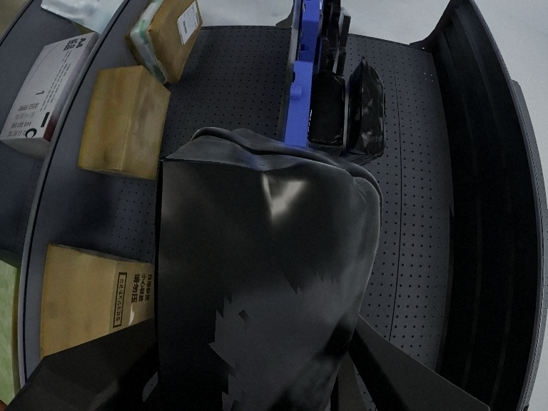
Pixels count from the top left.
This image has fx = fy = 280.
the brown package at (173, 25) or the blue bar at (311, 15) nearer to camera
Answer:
The blue bar
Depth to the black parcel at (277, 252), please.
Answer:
4.2 centimetres
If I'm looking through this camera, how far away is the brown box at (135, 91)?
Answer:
48.8 centimetres
